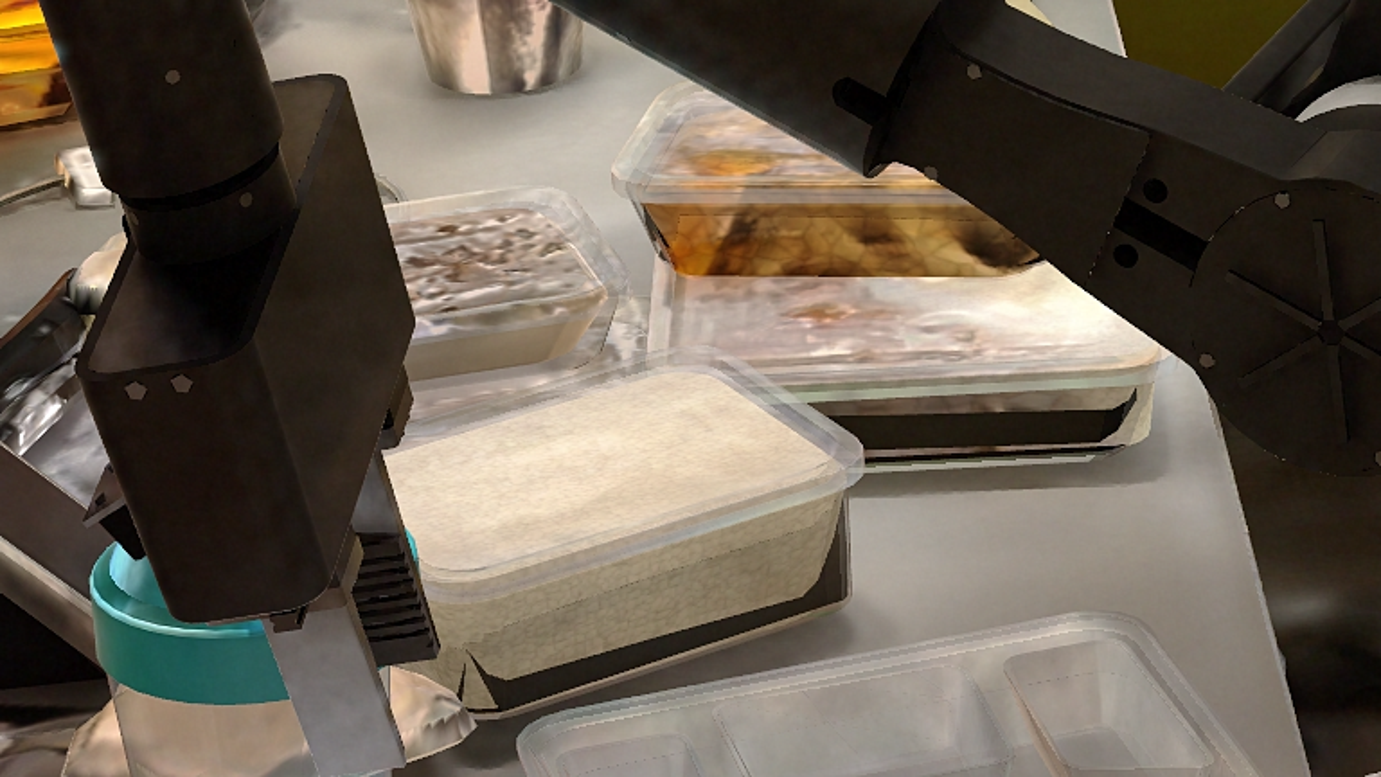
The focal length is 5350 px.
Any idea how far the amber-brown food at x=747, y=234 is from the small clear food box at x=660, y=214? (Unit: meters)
0.03

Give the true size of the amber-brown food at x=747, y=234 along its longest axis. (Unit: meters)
0.12

